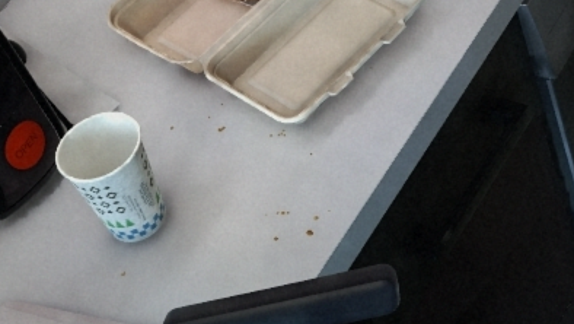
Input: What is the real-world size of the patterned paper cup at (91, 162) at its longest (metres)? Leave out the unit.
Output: 0.13
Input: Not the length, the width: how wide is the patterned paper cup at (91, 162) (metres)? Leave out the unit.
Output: 0.07
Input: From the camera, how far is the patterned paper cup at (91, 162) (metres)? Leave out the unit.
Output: 1.75
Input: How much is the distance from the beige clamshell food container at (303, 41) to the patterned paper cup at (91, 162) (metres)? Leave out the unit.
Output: 0.28
